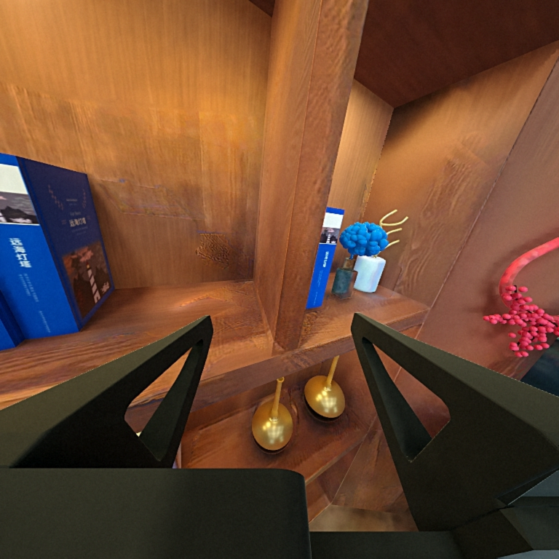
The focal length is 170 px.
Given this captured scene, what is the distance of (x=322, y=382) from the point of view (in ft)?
2.35

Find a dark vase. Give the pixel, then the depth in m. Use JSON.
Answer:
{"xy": [341, 277], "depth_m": 0.443}

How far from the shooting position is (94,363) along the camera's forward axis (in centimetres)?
20.5

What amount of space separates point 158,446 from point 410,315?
0.52m

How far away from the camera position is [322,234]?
1.077ft

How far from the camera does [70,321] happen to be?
236 millimetres

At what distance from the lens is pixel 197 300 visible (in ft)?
1.19

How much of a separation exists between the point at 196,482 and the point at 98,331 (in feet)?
1.10

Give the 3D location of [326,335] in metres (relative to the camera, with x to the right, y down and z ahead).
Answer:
(0.084, 0.100, 0.307)

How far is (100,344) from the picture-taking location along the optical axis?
23.1 cm

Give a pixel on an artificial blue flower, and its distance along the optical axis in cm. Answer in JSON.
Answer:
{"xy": [368, 244], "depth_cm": 36.5}

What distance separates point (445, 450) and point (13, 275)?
1.265ft

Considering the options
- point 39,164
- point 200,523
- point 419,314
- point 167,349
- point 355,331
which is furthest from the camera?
point 419,314

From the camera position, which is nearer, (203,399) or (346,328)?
(203,399)

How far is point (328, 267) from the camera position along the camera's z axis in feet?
1.21

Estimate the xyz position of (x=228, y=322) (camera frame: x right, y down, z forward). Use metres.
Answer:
(-0.091, 0.077, 0.307)

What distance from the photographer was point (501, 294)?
0.42 metres

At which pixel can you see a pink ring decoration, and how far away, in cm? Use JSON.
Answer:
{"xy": [523, 313], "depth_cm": 41.7}

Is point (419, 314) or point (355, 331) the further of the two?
point (419, 314)

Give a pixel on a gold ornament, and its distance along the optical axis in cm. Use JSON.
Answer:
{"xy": [263, 429], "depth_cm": 56.5}

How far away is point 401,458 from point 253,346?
0.706 ft
